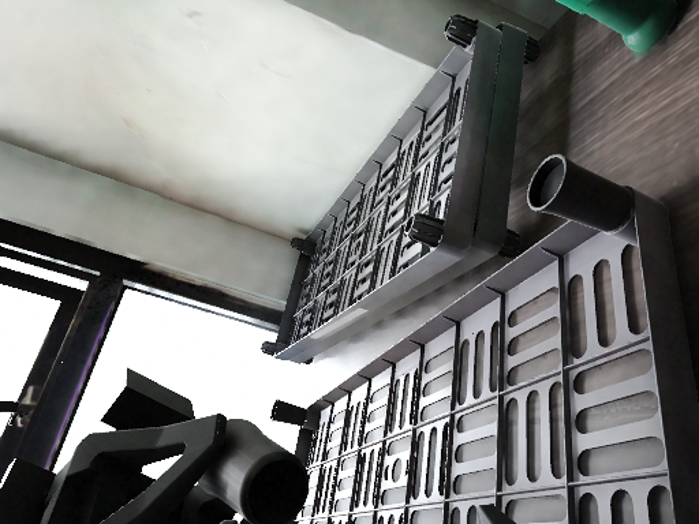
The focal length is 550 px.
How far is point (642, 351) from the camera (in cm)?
24.9
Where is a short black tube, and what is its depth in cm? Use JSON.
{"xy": [291, 412], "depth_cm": 67.8}
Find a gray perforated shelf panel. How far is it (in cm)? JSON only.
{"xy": [455, 324], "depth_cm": 42.1}
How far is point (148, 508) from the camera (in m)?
0.176
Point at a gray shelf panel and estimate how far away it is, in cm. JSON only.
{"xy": [477, 42], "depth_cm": 41.5}
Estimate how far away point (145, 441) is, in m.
0.204
